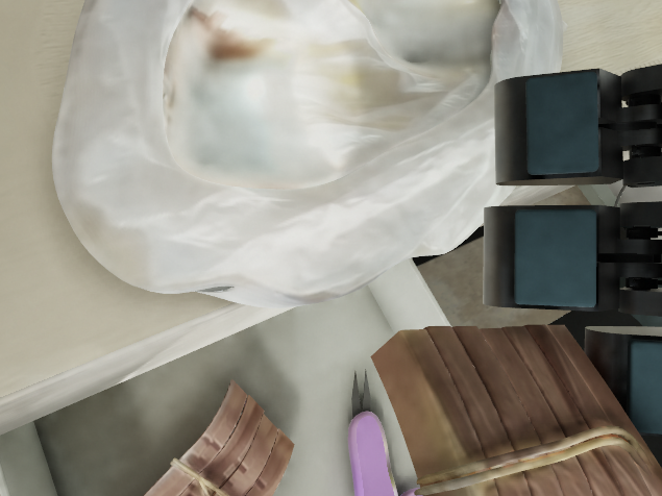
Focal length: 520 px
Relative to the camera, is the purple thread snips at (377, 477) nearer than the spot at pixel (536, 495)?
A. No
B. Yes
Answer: A
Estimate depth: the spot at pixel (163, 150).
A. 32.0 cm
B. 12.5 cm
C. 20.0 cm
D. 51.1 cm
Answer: C
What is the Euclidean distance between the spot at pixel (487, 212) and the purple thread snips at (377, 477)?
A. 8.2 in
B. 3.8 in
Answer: A
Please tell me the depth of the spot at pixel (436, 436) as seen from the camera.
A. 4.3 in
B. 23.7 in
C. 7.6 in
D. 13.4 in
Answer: A
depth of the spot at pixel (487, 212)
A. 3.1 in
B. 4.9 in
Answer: B
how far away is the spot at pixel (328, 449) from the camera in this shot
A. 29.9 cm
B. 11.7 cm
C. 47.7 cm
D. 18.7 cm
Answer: A
